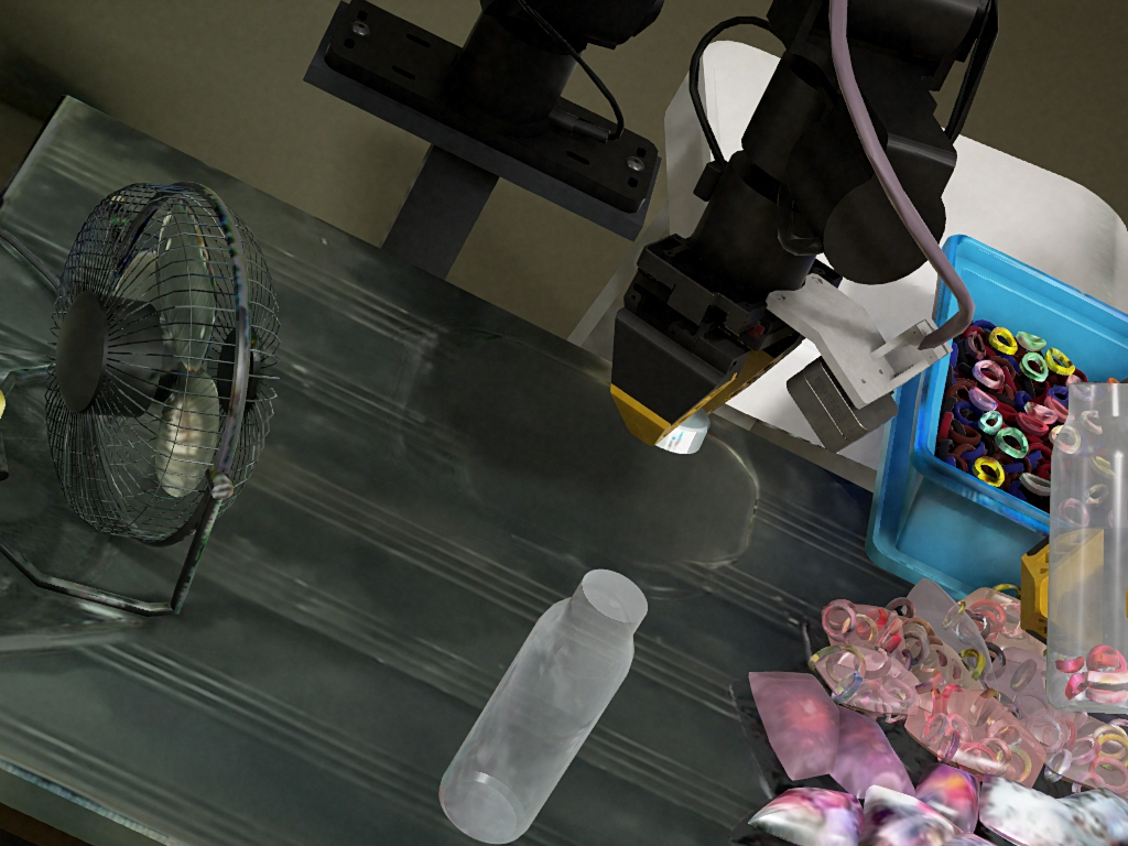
Operator: Is the clear bottle at (539, 740) more than 0.06 meters in width? True or false?
Robot: false
